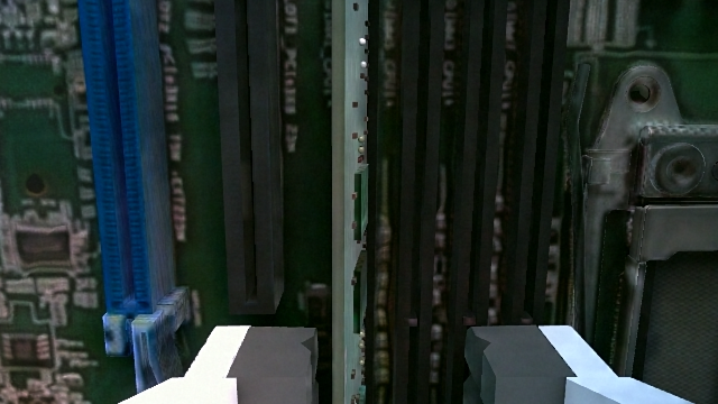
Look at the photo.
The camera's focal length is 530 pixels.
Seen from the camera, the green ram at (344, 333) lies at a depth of 66 mm.
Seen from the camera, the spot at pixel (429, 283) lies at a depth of 93 mm.
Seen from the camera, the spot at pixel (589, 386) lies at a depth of 60 mm.
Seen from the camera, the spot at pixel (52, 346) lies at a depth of 101 mm.
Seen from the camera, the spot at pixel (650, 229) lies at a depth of 89 mm.
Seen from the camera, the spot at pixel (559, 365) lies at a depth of 65 mm.
